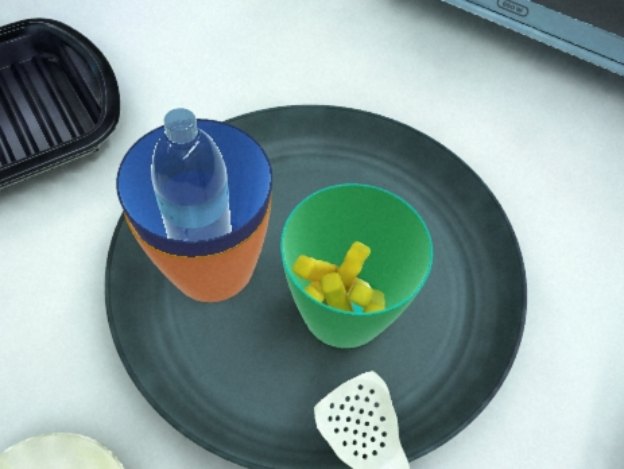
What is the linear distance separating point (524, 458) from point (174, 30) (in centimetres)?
42.9

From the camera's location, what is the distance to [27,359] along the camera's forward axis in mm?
338

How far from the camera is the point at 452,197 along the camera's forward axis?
394 mm

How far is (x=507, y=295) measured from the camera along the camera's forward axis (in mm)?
346

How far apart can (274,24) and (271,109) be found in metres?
0.146

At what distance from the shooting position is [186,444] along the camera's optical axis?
0.316 meters

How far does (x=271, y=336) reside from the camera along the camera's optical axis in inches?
13.50

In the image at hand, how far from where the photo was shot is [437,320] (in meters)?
0.352

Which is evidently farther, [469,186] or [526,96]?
[526,96]

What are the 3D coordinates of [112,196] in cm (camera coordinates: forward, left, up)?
(40.3, 14.1, 2.7)

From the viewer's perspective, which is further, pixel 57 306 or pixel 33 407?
pixel 57 306

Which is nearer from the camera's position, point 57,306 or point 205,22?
point 57,306

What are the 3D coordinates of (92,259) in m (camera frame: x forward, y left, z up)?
(0.375, 0.144, -0.016)

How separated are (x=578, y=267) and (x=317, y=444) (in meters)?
0.215

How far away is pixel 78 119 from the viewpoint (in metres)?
0.436

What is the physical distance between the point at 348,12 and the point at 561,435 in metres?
0.392

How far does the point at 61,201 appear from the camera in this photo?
0.399 m
